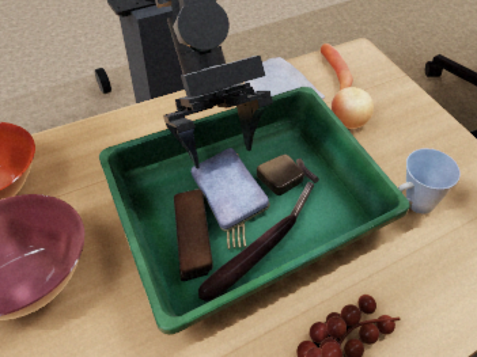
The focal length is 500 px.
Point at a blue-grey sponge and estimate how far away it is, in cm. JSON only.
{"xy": [220, 181], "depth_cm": 70.3}
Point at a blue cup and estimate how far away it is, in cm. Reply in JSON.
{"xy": [436, 167], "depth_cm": 72.2}
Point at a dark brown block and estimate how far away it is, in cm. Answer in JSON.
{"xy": [190, 217], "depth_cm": 65.2}
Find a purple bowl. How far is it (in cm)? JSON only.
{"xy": [44, 251], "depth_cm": 62.3}
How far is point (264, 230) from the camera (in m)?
0.677
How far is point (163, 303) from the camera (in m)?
0.546
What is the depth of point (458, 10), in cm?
208.4
